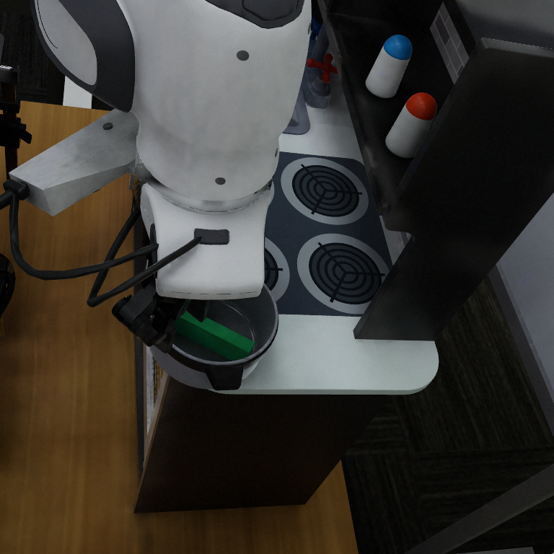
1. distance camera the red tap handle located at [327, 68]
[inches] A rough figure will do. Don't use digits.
Thirty-eight inches
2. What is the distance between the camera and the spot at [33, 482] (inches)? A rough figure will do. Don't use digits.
Forty-four inches
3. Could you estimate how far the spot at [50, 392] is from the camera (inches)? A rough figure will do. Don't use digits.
Forty-eight inches
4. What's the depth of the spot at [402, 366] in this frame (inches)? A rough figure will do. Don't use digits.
Thirty inches
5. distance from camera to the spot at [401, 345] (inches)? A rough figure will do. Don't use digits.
Thirty-one inches
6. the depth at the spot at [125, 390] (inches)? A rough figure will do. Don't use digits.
Forty-nine inches
